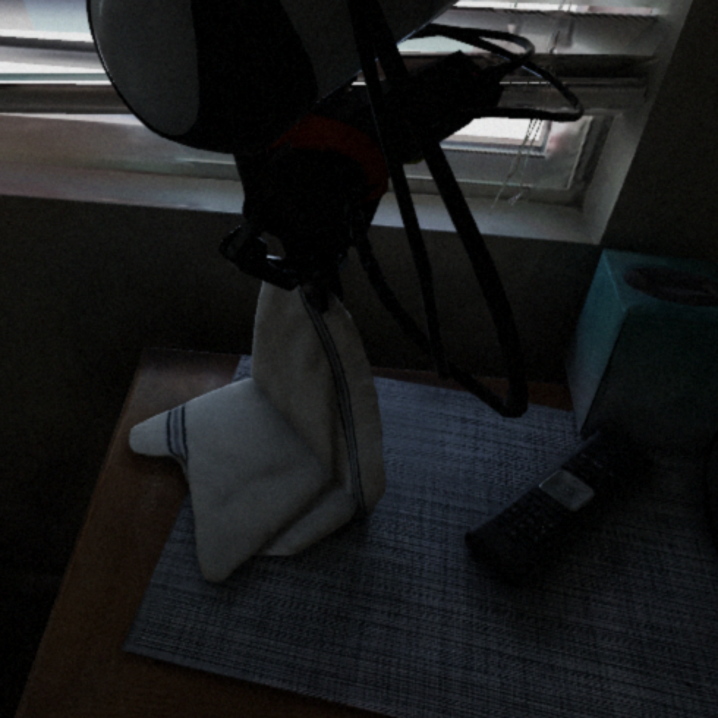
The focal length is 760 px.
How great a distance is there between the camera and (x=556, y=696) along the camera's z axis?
51.8 centimetres

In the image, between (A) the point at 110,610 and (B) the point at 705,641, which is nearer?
(A) the point at 110,610

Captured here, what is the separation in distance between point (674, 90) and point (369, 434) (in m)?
0.390

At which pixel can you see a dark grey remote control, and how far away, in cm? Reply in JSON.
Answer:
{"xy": [588, 491], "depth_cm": 63.2}

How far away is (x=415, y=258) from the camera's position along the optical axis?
0.824 feet

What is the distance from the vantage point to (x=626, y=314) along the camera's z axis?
2.109 feet

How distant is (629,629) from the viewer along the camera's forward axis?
0.569m

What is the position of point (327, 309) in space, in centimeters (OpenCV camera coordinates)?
(-2.7, -3.6, 56.8)

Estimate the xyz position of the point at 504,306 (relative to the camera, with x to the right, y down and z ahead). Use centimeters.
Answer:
(4.1, -1.5, 22.9)

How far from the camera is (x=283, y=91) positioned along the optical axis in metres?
0.264

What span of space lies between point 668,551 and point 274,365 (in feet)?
1.141

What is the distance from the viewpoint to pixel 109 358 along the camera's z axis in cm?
86.2

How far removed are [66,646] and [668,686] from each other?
40.7 centimetres

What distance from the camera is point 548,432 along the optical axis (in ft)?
2.349

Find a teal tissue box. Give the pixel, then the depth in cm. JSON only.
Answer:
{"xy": [635, 352], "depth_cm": 66.2}

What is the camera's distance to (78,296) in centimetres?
80.7

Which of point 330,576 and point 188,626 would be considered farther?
point 330,576

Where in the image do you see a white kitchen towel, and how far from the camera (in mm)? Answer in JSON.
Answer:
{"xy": [268, 449], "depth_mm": 644}

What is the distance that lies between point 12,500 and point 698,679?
0.875 m
